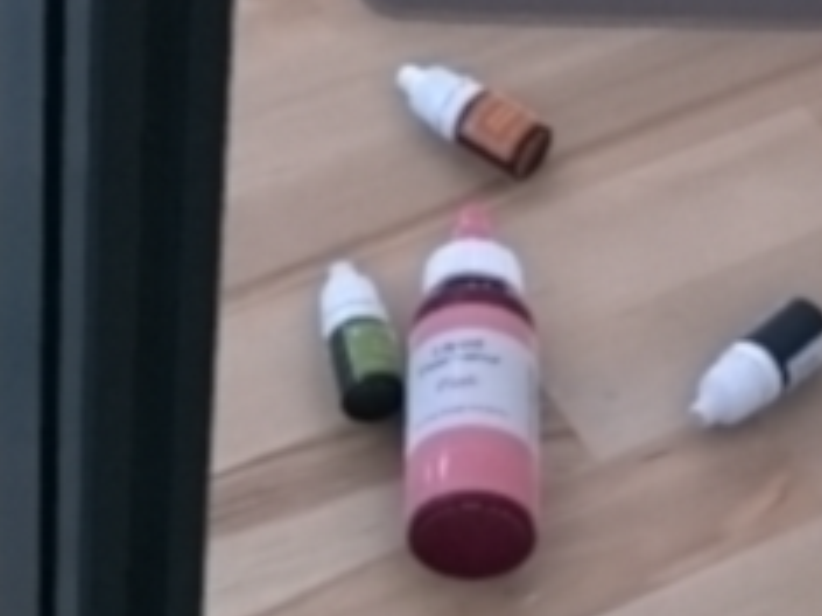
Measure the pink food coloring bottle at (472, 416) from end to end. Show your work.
Actual size ≈ 8.4 cm
Edge pixels: (472, 277), (472, 580)
Apparent size = 580 − 277 = 303 px
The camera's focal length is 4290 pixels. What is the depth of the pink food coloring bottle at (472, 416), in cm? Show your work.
Depth = focal length × actual size ÷ apparent size = 4290 × 8.4 ÷ 303 = 118.9 cm
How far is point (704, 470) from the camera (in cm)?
118.0
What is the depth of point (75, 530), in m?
0.569
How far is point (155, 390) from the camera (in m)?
0.563
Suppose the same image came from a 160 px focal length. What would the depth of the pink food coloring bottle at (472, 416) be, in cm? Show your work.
Depth = focal length × actual size ÷ apparent size = 160 × 8.4 ÷ 303 = 4.4 cm
